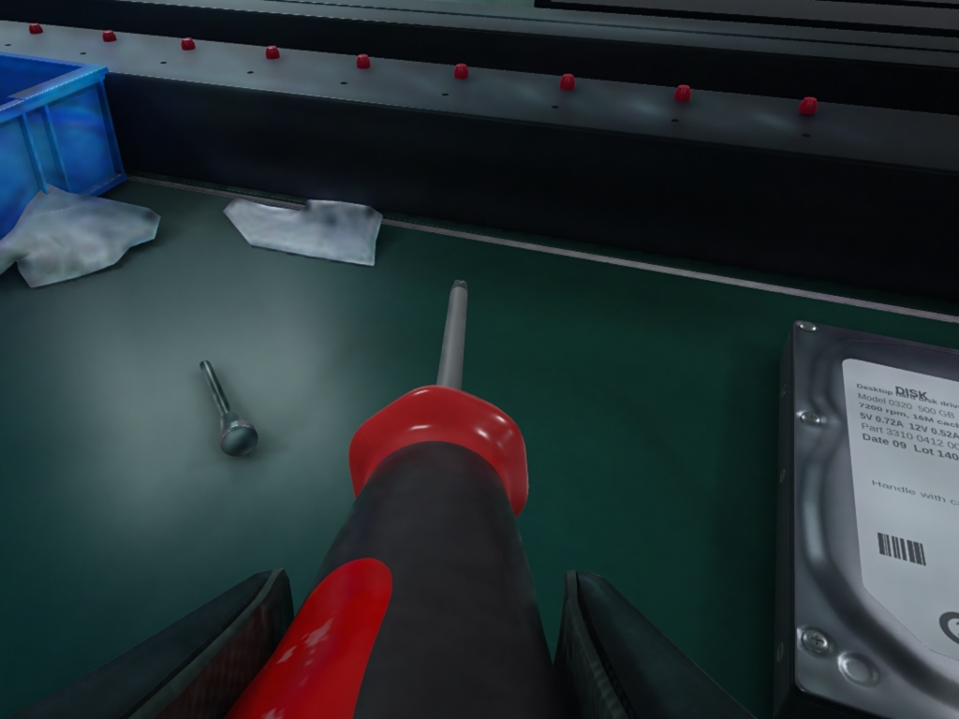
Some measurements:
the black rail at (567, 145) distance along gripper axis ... 25.8 cm
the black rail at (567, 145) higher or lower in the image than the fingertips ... higher
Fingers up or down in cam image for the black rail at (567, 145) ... up
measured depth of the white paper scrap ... 33.5 cm
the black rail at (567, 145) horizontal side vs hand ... right
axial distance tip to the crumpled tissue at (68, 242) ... 25.2 cm
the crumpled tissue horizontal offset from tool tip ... left by 17.3 cm
